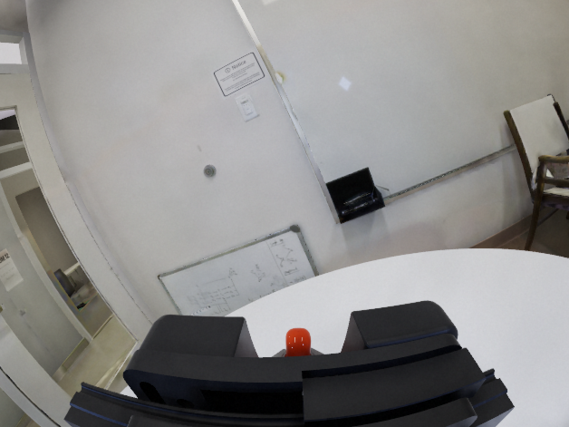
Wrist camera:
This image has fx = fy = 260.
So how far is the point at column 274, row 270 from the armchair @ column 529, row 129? 1476 millimeters
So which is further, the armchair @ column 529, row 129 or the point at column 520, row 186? the point at column 520, row 186
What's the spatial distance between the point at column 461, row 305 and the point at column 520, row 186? 1348 millimeters
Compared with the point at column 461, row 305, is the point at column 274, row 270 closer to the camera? no
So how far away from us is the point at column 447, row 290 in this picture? 308 millimeters
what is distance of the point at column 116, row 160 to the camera 1168 millimeters
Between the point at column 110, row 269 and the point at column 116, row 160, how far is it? 666 millimeters
